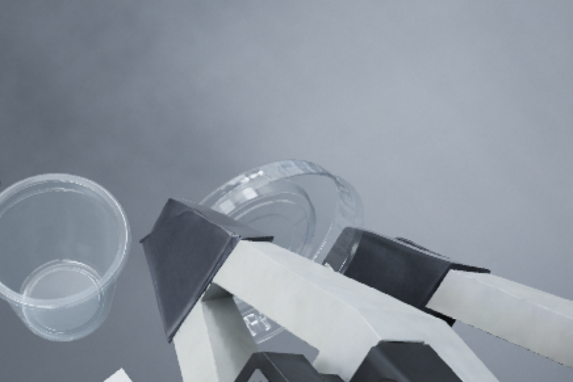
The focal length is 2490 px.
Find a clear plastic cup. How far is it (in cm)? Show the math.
Position in the image: (79, 223)
Endpoints: (2, 190), (111, 304)
Apparent size = √((111 - 2)² + (304 - 190)²) = 158 px
Real size ≈ 4.4 cm
Distance from the camera = focal length × real size / apparent size = 2490 × 4.4 / 158 = 69.3 cm
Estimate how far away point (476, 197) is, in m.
0.721
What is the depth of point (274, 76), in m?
0.747
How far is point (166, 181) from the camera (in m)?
0.732
